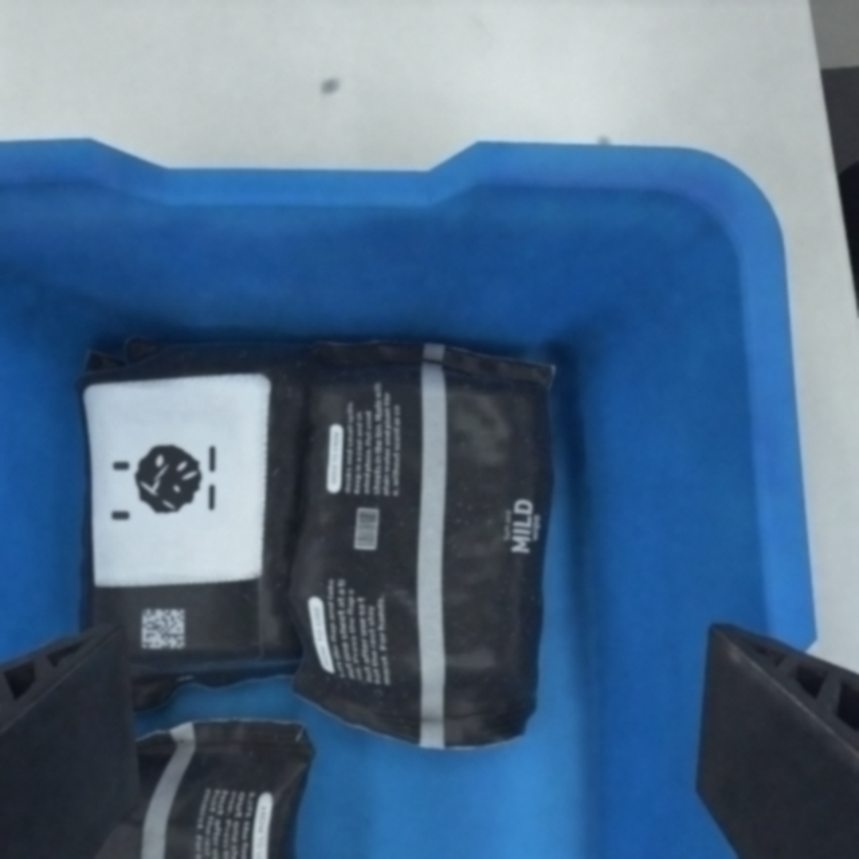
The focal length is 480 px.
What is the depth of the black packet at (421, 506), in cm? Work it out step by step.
Actual span ≈ 12.9 cm
Edges: (403, 741), (434, 345)
Span in pixels = sqrt((434 - 403)^2 + (741 - 345)^2) = 397 px
Depth = focal length * actual span / span in pixels = 480 * 12.9 / 397 = 15.6 cm
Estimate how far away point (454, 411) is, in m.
0.151
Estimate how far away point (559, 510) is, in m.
0.181
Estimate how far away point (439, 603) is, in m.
0.144
